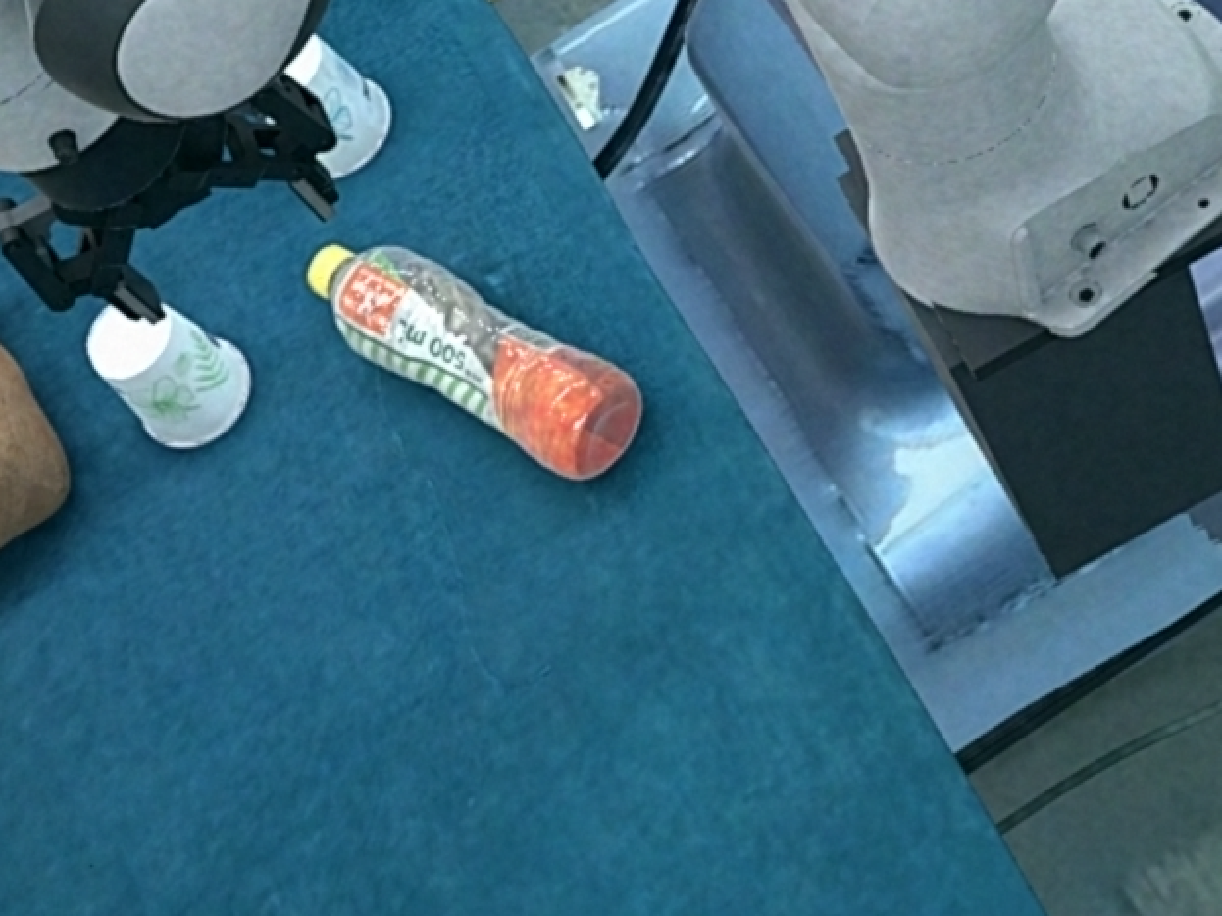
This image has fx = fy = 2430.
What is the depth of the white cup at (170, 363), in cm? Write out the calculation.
True size ≈ 6.0 cm
Edges: (129, 405), (203, 331)
Size in the image = sqrt((203 - 129)^2 + (405 - 331)^2) = 105 px
Distance from the camera = focal length * true size / size in the image = 2430 * 6.0 / 105 = 138.9 cm
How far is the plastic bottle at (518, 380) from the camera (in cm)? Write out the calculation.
True size ≈ 19.6 cm
Edges: (333, 274), (627, 443)
Size in the image = sqrt((627 - 333)^2 + (443 - 274)^2) = 339 px
Distance from the camera = focal length * true size / size in the image = 2430 * 19.6 / 339 = 140.5 cm
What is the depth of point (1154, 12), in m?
1.262
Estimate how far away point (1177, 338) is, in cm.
136.8
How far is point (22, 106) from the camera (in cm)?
92.0
